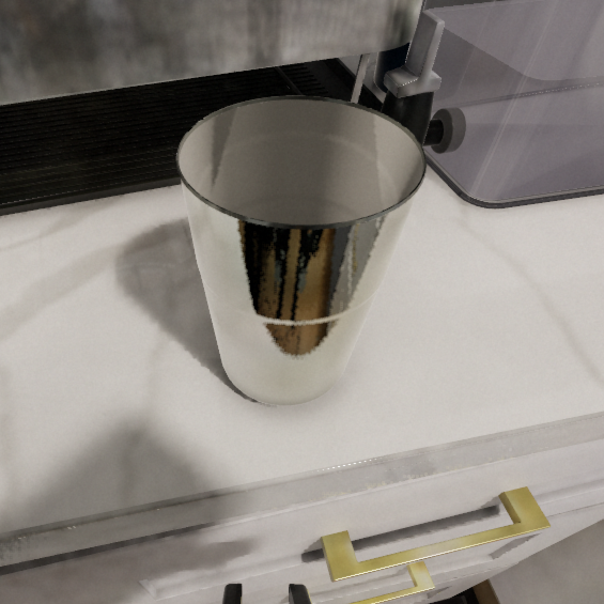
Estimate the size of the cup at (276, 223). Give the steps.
Actual size ≈ 9.7 cm
Opposite edges: (222, 361), (327, 97)
Apparent size = √((327 - 222)² + (361 - 97)²) = 284 px
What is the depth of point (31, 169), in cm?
28.3
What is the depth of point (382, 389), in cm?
19.1
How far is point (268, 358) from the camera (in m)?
0.151
